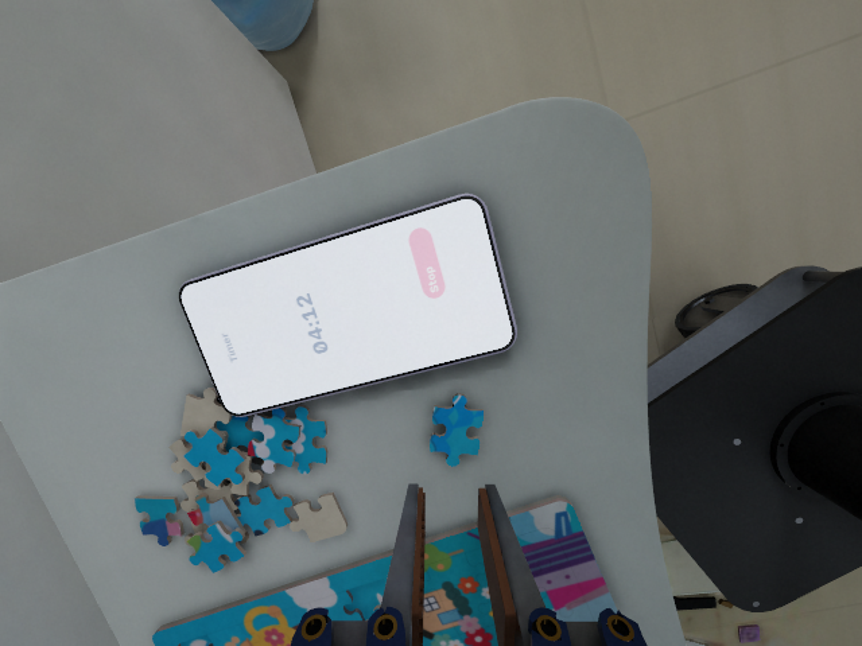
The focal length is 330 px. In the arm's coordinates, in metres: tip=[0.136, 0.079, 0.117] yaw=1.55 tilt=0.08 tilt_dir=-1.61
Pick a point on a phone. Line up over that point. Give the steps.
Phone: at (387, 299)
Going straight down, the gripper lands at: (452, 454)
Offset right in the picture ≈ -0.035 m
Offset up in the picture ≈ 0.089 m
Picture right, in the arm's axes = (cos(yaw), sin(yaw)) = (cos(1.55), sin(1.55)) = (0.021, 1.000)
Picture up, in the arm's axes = (-sin(yaw), cos(yaw)) = (-1.000, 0.021)
Move = offset right × picture right + offset up × picture up = -0.035 × (0.021, 1.000) + 0.089 × (-1.000, 0.021) = (-0.090, -0.033) m
New position = tip + move = (0.136, 0.079) + (-0.090, -0.033) = (0.046, 0.046) m
Length of the move = √((-0.090)² + (-0.033)²) = 0.096 m
Lined up before moving (within 0.02 m)? 0.096 ≥ 0.02, so no
